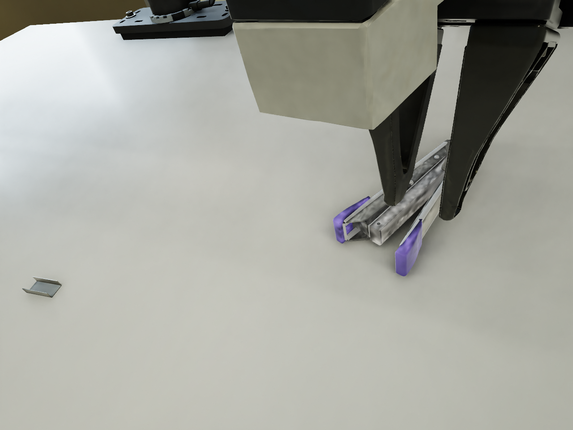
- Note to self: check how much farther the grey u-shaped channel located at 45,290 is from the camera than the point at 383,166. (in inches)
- Approx. 3.1 inches.
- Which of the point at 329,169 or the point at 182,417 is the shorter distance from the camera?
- The point at 182,417.
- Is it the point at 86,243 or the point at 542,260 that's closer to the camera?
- The point at 542,260.
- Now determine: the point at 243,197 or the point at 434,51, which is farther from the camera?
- The point at 243,197.
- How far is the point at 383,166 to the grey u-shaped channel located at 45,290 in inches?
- Approx. 8.4 inches.
